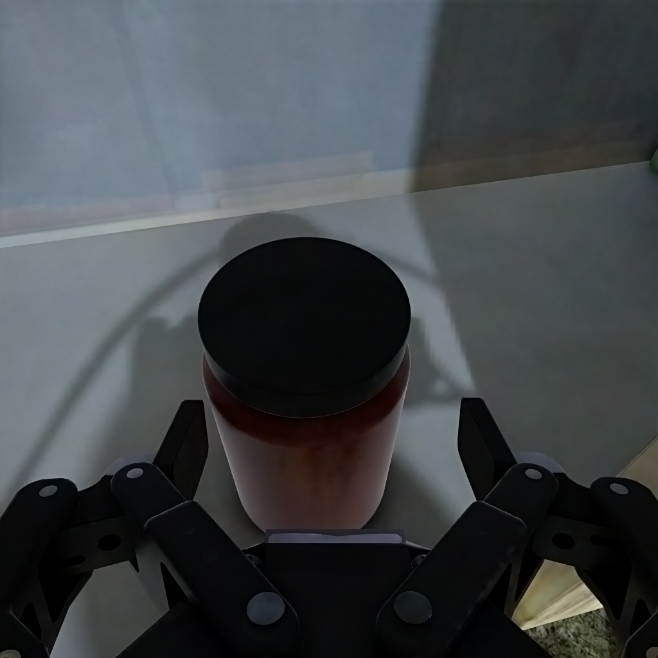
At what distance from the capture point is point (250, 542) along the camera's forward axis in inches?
9.07

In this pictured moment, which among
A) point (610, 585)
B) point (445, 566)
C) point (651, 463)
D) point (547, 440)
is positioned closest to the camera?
point (445, 566)

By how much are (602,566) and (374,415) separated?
0.069m

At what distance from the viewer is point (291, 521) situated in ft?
0.663

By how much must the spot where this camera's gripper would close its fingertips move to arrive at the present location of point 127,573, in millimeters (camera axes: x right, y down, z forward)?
(-89, 79, 36)

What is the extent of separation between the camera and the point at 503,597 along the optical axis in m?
0.110

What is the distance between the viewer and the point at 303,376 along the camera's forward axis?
0.140 metres

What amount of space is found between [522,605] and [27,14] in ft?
1.267

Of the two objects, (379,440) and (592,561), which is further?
(379,440)

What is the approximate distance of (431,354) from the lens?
0.986 feet

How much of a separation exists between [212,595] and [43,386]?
23.8cm

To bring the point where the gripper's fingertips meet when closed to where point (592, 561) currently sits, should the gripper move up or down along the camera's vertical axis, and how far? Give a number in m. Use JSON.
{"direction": "down", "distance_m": 0.030}

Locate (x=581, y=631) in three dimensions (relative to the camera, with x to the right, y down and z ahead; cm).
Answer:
(38.7, 46.4, 78.2)

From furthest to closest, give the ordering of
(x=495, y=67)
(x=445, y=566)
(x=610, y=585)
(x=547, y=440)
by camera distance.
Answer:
1. (x=495, y=67)
2. (x=547, y=440)
3. (x=610, y=585)
4. (x=445, y=566)

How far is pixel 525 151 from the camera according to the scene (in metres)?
0.402

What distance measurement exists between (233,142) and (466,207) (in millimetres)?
180

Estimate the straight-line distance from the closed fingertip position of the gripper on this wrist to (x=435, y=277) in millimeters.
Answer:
183

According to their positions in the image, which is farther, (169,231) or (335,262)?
(169,231)

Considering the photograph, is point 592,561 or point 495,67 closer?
point 592,561

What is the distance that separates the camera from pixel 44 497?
0.120 meters

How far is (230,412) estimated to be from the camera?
0.158 meters

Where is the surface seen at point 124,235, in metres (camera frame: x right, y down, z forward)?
(-0.147, -0.067, 0.369)

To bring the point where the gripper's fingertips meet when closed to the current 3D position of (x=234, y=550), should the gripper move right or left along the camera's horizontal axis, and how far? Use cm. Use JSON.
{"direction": "left", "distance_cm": 2.0}

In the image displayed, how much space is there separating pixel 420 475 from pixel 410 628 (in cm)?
17.2

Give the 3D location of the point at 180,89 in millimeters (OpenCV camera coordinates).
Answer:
(-90, -144, 308)

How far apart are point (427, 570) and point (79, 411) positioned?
0.234m

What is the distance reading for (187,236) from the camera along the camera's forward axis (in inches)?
14.53
